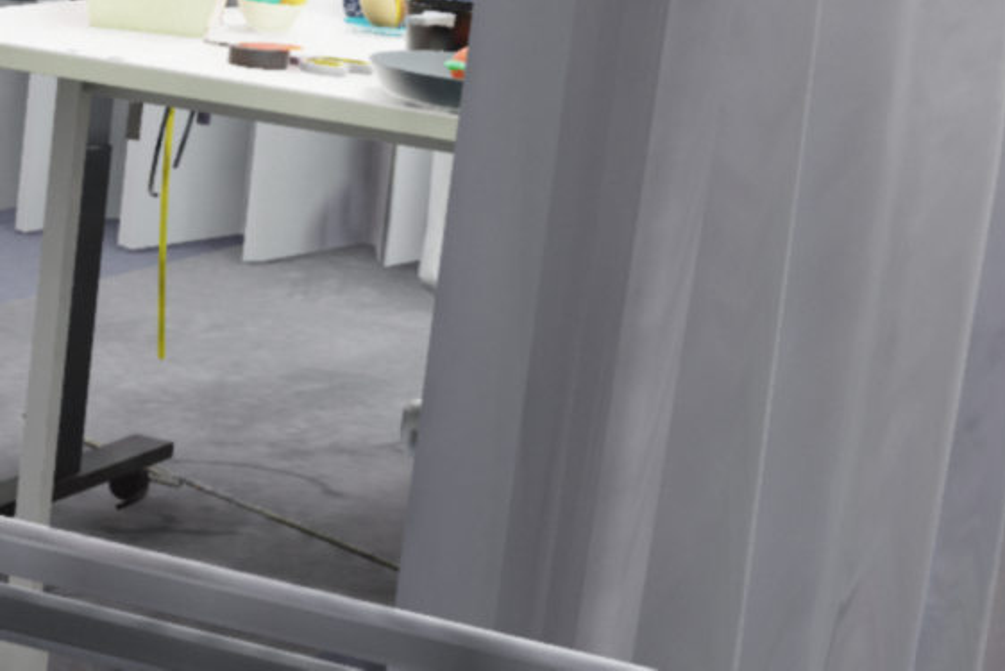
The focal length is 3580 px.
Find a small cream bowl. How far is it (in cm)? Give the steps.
Location: (279, 18)
Opposite edges: (241, 11), (296, 21)
Size in pixels = √((296 - 241)² + (21 - 11)²) = 56 px
Physical size ≈ 6.5 cm
Distance = focal length × physical size / size in pixels = 3580 × 6.5 / 56 = 415.5 cm
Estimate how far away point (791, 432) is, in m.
2.80
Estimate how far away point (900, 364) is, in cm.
300.6
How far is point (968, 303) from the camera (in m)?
3.09
